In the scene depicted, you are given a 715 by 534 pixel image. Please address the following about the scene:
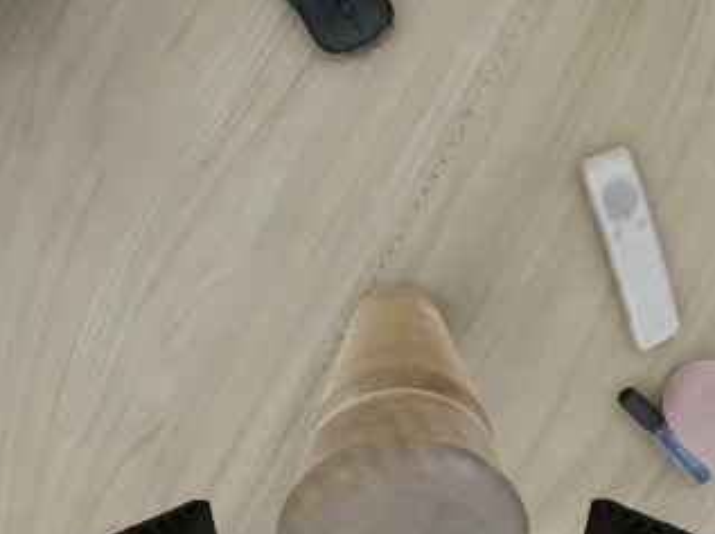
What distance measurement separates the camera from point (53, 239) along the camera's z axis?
0.325 metres

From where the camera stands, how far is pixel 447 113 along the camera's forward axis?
292 mm

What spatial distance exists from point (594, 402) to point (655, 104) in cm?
22.6

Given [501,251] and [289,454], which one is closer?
[501,251]

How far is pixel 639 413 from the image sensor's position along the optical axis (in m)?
0.289

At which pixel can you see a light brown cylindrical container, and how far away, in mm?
(409, 323), 213 mm

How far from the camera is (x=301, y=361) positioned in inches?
12.59

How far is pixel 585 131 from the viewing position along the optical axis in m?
0.286

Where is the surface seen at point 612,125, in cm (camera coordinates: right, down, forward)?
(17.8, -9.8, 28.4)

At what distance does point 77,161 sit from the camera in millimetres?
315

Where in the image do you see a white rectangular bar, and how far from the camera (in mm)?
(643,269), 281 mm

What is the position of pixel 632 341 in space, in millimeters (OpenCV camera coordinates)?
(198, 58, 298)

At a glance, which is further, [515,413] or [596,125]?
[515,413]

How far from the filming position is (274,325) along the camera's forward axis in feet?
1.043

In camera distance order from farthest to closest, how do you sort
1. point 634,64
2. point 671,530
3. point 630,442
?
point 630,442
point 634,64
point 671,530

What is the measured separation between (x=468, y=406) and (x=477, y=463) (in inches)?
1.66

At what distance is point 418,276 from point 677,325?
197 mm

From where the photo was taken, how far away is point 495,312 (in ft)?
1.004

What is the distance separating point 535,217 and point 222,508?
33.0 cm
